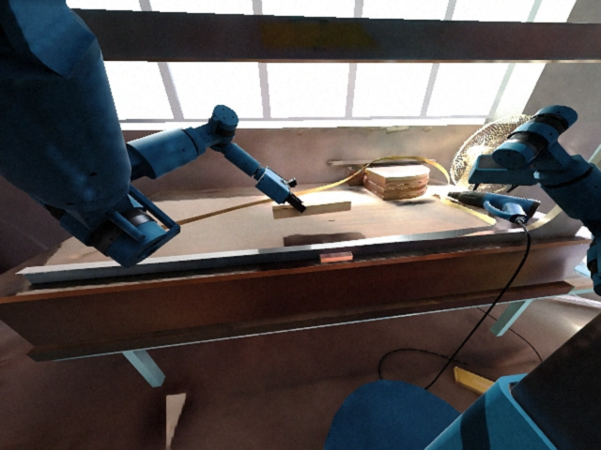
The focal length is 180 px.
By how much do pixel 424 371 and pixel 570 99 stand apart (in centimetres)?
191.6

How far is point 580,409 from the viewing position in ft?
0.520

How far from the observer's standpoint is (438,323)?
3.806 ft

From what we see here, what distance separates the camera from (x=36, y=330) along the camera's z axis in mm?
468

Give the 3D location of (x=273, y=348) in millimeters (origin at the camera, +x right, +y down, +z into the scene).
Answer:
(-157, 722, 1047)

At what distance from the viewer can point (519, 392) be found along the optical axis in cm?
20.2

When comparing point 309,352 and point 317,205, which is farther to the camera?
point 309,352

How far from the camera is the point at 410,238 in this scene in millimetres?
510

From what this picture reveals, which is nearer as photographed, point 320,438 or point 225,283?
point 225,283

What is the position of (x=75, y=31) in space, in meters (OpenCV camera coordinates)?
(-0.129, -0.111, 0.103)

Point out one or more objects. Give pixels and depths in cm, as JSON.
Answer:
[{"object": "long narrow board", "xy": [362, 164], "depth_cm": 105.4}, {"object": "blue heat gun", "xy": [519, 213], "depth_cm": 61.7}, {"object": "rounded shelf board", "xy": [391, 171], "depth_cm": 94.8}, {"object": "electric fan", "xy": [462, 167], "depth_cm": 106.4}, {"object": "light brown wooden block", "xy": [341, 206], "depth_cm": 58.9}]

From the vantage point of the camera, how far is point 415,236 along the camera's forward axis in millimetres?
514

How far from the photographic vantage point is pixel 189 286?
18.25 inches

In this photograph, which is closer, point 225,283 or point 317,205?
point 225,283

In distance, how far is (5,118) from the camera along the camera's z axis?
0.094 m

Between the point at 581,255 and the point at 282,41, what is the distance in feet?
3.661

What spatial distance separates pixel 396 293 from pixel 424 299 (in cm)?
11.4

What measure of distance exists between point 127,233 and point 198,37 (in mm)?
306
